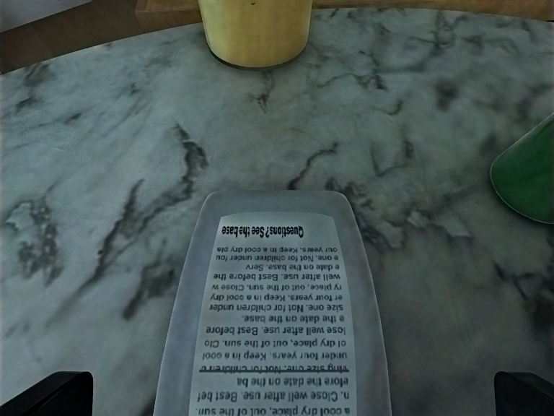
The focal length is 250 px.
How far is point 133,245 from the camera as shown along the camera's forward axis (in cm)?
12.9

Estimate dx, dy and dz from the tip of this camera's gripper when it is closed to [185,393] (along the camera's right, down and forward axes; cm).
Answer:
(-2.8, 0.4, 0.1)

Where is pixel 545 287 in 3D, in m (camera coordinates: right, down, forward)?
(0.130, 0.039, 0.121)

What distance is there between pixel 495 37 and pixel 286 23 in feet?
0.615

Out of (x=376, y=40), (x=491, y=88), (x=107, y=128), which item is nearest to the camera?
(x=107, y=128)

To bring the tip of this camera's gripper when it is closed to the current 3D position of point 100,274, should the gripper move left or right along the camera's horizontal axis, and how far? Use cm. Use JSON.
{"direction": "left", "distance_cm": 8.9}

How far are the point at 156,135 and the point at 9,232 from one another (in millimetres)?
92

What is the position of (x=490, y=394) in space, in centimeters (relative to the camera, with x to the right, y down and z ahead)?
(8.7, 7.6, 10.2)

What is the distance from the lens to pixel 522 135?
0.540 ft

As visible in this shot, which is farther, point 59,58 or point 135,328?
point 59,58

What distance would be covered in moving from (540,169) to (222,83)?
19.2cm

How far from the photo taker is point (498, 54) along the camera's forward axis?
0.666 ft

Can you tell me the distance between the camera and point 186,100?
176 millimetres

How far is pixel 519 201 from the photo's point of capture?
0.133 m

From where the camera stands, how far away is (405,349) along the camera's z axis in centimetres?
10.9

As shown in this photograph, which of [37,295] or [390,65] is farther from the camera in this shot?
[390,65]

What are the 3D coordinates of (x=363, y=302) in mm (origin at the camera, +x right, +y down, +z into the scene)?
(27, 30, 78)

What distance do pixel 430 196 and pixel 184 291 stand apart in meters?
0.137

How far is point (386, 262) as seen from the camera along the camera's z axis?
126mm

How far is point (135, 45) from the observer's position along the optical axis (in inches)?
8.04

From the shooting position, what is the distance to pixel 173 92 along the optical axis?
0.180 metres

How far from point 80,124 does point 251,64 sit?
4.88 inches

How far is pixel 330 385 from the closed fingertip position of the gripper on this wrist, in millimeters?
12

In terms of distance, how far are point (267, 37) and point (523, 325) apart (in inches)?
8.42

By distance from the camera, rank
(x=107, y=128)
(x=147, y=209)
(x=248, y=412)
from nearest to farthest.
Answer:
(x=248, y=412) → (x=147, y=209) → (x=107, y=128)

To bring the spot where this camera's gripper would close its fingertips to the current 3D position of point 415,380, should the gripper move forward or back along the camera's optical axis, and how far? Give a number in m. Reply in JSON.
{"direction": "forward", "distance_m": 0.038}

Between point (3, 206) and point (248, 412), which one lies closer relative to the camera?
point (248, 412)
